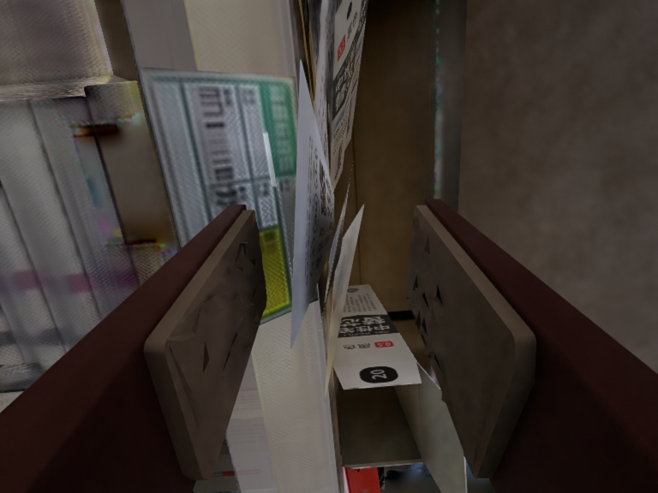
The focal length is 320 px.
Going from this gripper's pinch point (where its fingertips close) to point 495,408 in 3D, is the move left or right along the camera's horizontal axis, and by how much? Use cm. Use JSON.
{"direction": "right", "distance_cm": 1.6}

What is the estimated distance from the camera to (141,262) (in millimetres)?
191

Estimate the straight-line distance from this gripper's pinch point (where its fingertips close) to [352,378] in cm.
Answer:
9.9

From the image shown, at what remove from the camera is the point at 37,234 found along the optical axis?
0.184 m

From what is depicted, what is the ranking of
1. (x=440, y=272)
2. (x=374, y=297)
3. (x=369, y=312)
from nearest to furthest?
(x=440, y=272) → (x=369, y=312) → (x=374, y=297)

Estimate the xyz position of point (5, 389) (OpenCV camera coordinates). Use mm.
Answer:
(-224, 99, 218)

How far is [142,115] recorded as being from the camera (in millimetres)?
167

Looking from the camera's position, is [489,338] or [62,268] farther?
[62,268]

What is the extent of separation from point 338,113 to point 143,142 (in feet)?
0.358

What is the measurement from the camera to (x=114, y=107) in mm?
166

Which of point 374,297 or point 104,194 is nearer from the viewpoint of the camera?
point 104,194

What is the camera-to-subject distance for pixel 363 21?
0.171 meters

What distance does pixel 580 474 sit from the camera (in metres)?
0.024

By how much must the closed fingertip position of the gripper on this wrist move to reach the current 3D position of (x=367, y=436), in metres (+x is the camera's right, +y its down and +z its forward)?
(0.022, 0.111, 0.119)

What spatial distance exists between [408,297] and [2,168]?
22.9cm

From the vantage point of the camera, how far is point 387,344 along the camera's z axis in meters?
0.185

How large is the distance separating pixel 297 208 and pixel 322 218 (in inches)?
1.28

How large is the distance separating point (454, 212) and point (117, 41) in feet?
0.814

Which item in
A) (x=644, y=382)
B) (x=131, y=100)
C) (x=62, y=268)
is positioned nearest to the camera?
(x=644, y=382)

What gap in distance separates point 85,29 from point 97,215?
11.2cm

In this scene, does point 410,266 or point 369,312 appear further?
point 369,312

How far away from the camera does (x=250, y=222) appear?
0.198 feet

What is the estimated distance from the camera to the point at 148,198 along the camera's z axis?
0.180m

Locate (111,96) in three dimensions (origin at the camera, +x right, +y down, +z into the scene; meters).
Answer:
(-0.113, -0.078, 0.164)

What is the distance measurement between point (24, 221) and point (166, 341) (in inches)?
8.72

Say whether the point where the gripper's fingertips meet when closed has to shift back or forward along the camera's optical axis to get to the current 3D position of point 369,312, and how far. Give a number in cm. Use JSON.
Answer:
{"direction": "forward", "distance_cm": 18.0}

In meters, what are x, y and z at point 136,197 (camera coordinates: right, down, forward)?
(-0.110, -0.028, 0.179)
